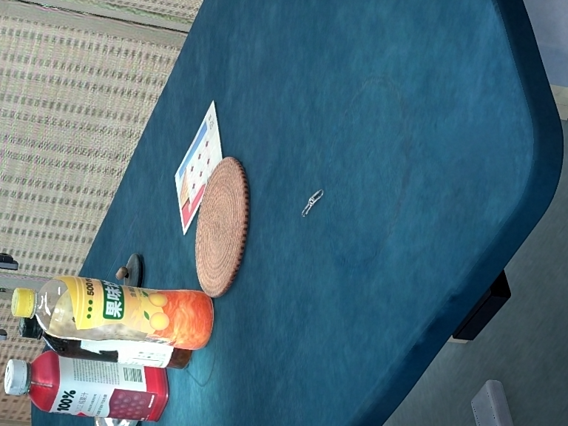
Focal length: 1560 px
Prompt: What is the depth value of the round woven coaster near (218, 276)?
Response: 1.70 m

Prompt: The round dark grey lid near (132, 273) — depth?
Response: 2.00 m

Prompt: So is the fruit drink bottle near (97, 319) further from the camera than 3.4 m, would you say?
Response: No

